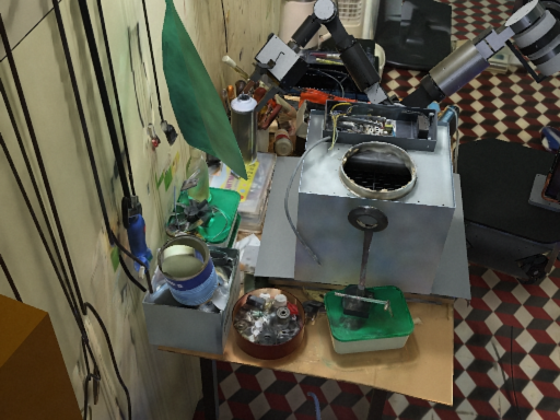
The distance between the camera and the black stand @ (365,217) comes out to 1.33 m.
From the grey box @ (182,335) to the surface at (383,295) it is 0.46 m.
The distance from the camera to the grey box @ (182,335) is 1.43 m.
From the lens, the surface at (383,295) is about 1.51 m away.
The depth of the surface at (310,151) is 1.48 m.
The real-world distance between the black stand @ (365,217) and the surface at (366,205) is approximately 0.04 m.
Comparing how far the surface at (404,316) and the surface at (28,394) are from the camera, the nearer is the surface at (28,394).
